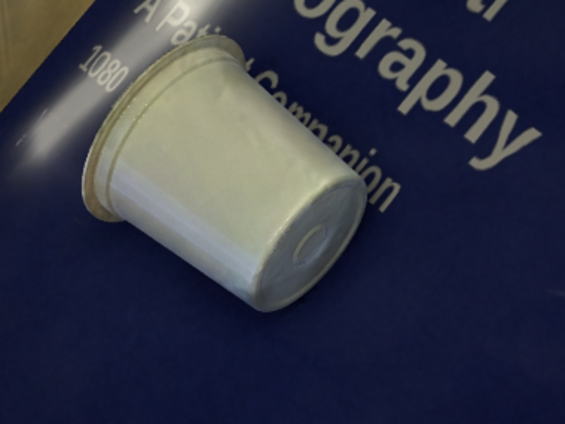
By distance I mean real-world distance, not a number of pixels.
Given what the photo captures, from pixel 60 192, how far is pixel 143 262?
3.2 cm

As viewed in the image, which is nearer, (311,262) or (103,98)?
(311,262)

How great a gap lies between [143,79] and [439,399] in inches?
3.66

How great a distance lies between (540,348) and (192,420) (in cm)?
8.2

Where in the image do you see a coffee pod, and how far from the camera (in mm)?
(182, 174), 387 mm

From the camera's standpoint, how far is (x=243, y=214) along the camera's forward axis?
382 mm

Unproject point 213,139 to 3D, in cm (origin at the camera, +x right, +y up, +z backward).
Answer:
(-1.5, 1.5, -38.7)

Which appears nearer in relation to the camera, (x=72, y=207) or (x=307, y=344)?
(x=307, y=344)

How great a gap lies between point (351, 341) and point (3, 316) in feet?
0.30

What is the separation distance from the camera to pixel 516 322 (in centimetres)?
39.0

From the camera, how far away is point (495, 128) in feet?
1.34

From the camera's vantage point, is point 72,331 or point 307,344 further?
point 72,331

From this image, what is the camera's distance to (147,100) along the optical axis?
39.1cm

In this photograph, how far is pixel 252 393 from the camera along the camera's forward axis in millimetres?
410

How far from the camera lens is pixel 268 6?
1.459ft

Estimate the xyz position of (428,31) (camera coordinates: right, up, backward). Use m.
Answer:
(0.034, 0.042, -0.424)

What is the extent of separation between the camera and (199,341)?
0.42 metres

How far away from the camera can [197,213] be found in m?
0.39
